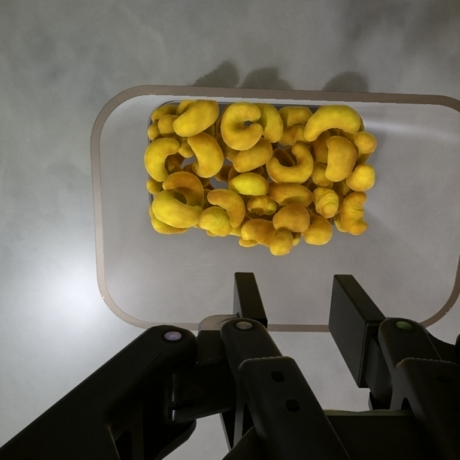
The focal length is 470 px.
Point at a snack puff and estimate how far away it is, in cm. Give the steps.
Location: (342, 122)
Endpoints: (306, 123), (360, 121)
Span in the image = √((360 - 306)² + (123 - 121)²) = 54 px
Actual span ≈ 3.4 cm
Distance = focal length · actual span / span in the image = 470 · 3.4 / 54 = 29.6 cm
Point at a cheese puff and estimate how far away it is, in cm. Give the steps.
Location: (293, 216)
Endpoints: (273, 217), (309, 217)
Span in the image = 309 - 273 = 36 px
Actual span ≈ 2.3 cm
Distance = focal length · actual span / span in the image = 470 · 2.3 / 36 = 30.0 cm
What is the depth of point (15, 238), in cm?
34.7
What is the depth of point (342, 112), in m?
0.288
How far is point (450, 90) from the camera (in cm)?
32.8
